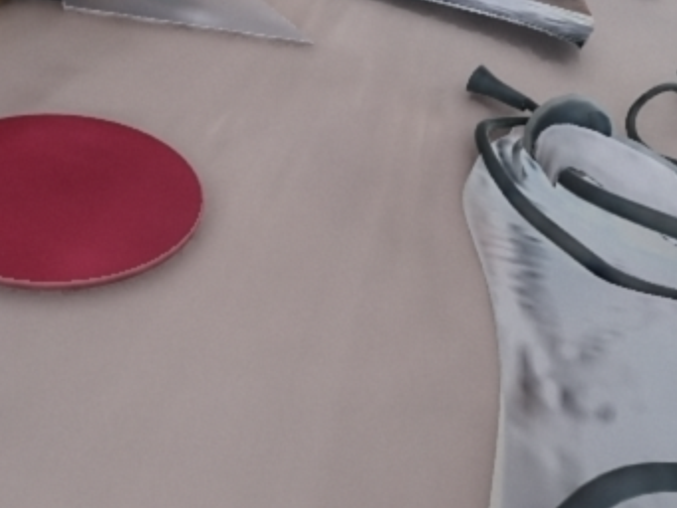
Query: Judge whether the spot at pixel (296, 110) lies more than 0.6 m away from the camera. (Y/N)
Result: N
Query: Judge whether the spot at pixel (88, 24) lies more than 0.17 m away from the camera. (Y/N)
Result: Y
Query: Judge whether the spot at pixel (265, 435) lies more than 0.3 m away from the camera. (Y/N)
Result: N
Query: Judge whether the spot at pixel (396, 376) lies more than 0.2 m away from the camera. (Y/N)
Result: N
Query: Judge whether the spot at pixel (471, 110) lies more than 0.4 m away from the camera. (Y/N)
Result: N
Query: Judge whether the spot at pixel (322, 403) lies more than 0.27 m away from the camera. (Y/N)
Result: N
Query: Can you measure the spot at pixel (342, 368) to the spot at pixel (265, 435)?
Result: About 0.030 m apart.
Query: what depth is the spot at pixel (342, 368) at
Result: 0.150 m, roughly.
